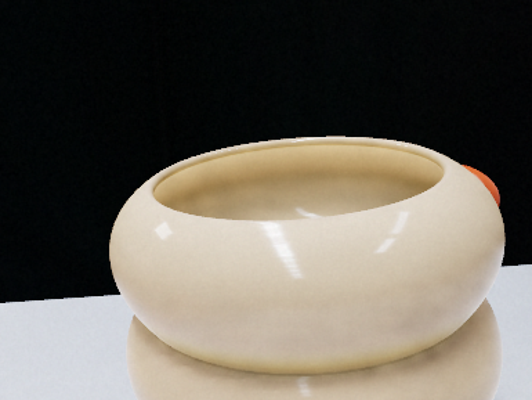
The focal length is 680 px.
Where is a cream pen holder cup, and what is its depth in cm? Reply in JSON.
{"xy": [311, 364], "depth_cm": 14.6}
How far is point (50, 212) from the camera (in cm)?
115.9
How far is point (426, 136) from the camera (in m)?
1.198
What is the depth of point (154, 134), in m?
1.122
